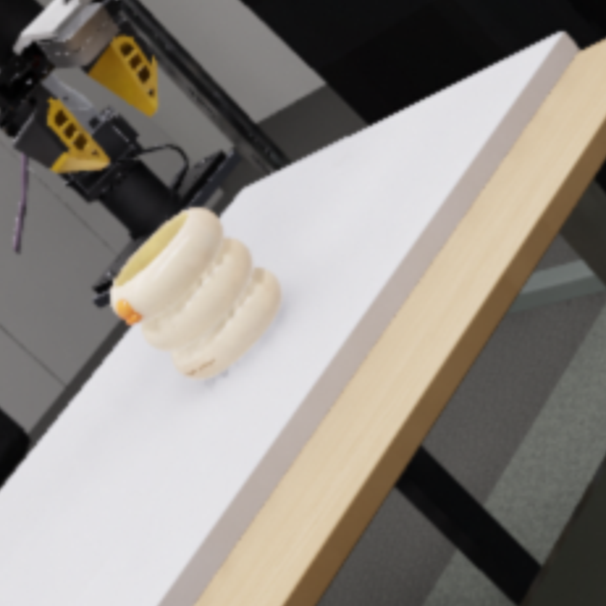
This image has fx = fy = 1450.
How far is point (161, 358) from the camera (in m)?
1.240
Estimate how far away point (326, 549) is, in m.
0.789
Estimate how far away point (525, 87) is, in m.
1.052
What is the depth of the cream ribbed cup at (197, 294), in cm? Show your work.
Actual size ≈ 10.2 cm
Edges: (149, 343), (246, 246)
Size in the image = √((246 − 149)² + (343 − 246)²) = 137 px
Depth = focal length × actual size ÷ size in the image = 1450 × 10.2 ÷ 137 = 108.0 cm
